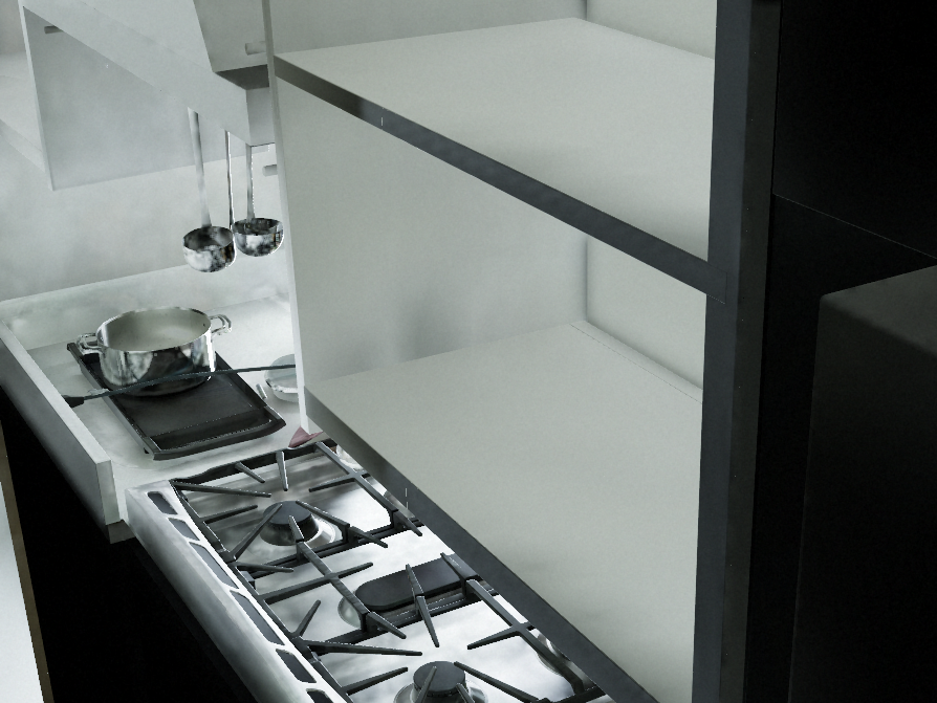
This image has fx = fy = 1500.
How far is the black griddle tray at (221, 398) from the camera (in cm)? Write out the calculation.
Actual span ≈ 23.1 cm
Edges: (127, 430), (266, 402)
Span in the image = √((266 - 127)² + (430 - 402)²) = 142 px
Distance from the camera = focal length × actual span / span in the image = 1500 × 23.1 / 142 = 244.0 cm
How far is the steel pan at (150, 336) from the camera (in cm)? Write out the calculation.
Actual span ≈ 22.6 cm
Edges: (99, 355), (231, 329)
Span in the image = √((231 - 99)² + (355 - 329)²) = 135 px
Distance from the camera = focal length × actual span / span in the image = 1500 × 22.6 / 135 = 251.1 cm
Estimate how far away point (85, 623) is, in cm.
260.0
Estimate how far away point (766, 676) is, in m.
0.868
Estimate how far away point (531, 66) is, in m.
1.177
